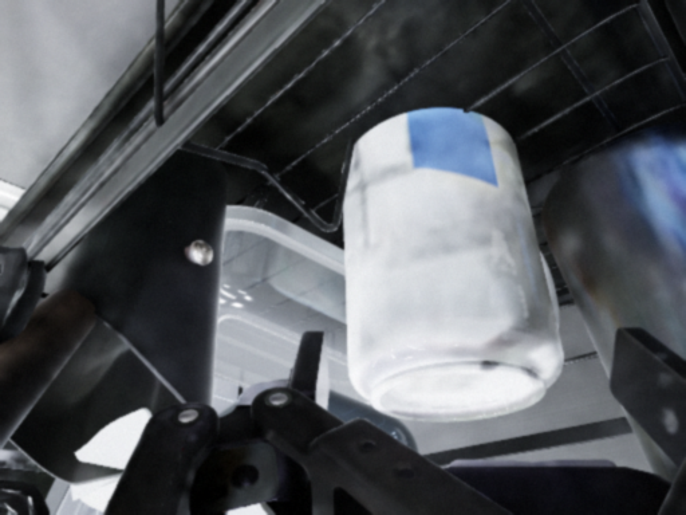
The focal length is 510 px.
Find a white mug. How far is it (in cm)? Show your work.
Pixel: (425, 179)
Endpoints: (441, 107), (459, 421)
Apparent size = sqrt((459 - 441)**2 + (421 - 107)**2) = 315 px
Actual size ~ 11.8 cm
Depth = focal length * actual size / apparent size = 510 * 11.8 / 315 = 19.1 cm
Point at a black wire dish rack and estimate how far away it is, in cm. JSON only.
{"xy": [219, 83], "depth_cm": 8.8}
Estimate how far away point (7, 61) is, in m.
0.230
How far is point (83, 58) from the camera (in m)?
0.229
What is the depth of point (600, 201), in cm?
20.4
